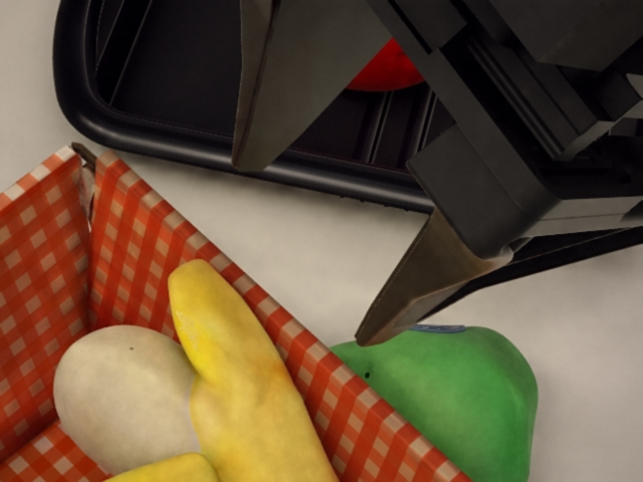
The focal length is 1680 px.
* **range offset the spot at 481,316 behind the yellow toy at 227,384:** 14.1 cm
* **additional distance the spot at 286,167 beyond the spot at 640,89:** 32.7 cm
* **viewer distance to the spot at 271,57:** 35.3 cm
